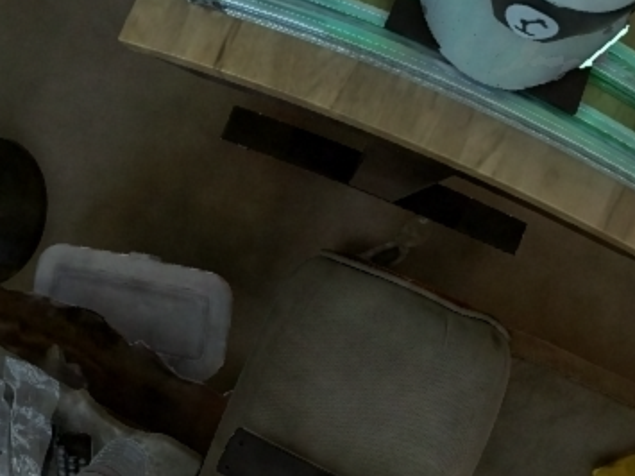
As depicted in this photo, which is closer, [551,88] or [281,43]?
[551,88]

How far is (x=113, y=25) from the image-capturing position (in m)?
1.211

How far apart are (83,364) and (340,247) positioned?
590 millimetres

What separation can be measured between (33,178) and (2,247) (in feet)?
0.562

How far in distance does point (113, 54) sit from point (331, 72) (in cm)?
92.6

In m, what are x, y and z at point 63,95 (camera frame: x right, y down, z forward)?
(-0.587, -0.343, 1.209)

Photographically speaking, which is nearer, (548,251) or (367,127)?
(367,127)

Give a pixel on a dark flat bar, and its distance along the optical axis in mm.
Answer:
(265,459), 472 mm

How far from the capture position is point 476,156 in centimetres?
47.2

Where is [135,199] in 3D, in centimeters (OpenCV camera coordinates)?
(-40.0, -9.1, 120.8)

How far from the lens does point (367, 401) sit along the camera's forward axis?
0.487m

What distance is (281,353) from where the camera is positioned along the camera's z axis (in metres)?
0.519

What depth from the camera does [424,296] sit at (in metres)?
0.523

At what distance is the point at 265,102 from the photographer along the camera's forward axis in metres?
1.211

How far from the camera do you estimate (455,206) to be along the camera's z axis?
1080 mm

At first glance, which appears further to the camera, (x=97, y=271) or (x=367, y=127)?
(x=97, y=271)

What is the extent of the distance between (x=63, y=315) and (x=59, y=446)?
0.918 feet

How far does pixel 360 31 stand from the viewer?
0.435 m
